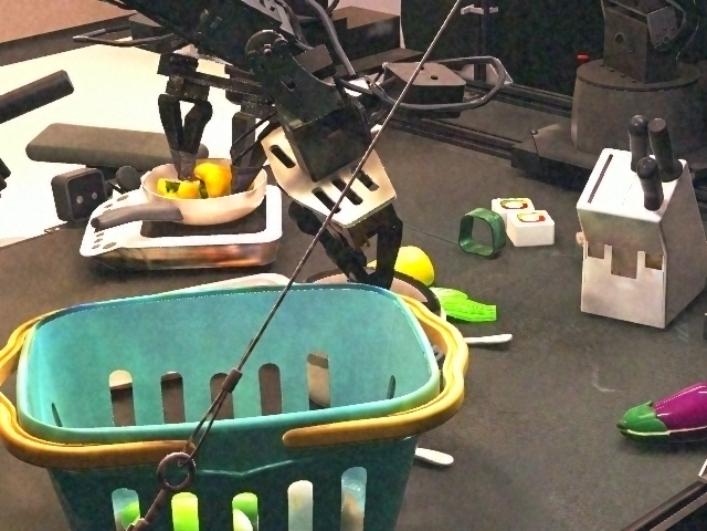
Q1. Does the black-handled utensil located at (x=663, y=145) or the white sushi slice located at (x=538, y=227) sit farther from the camera?
A1. the white sushi slice

Q2. Where along the depth axis is the green band located at (x=496, y=221), counting from the camera? Measure in metres.
A2. 1.381 m

Q3. What's the spatial distance between the toy eggplant located at (x=681, y=426) and the green band located at (x=496, y=221)? Measure in metres.
A3. 0.377 m

Q4. Work out how far the knife block located at (x=636, y=248) is from the camera's viewpoint. Measure in metres.
A4. 1.217 m

Q5. Camera-wise, the toy eggplant located at (x=681, y=426) or point (x=505, y=322), which is closer?
A5. the toy eggplant located at (x=681, y=426)

Q6. So how much further back is point (x=527, y=93) than point (x=323, y=310), then? Measure in metres.
A6. 0.815 m

